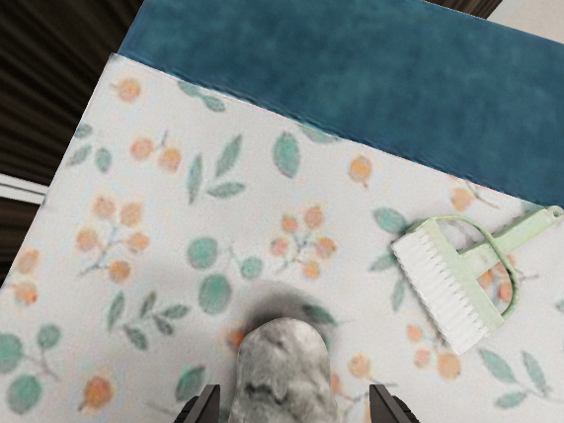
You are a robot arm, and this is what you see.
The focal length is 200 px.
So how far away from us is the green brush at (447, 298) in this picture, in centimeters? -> 16.5 centimetres
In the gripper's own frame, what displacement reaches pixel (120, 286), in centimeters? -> 15.3 centimetres left; 5.4 centimetres up; 5.4 centimetres forward
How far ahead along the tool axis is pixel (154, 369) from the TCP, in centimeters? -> 5.4 centimetres
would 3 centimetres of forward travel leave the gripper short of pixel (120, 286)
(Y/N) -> Y
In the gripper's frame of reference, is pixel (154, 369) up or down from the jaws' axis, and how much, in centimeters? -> 1.5 centimetres down
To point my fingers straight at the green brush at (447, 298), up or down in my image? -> Up
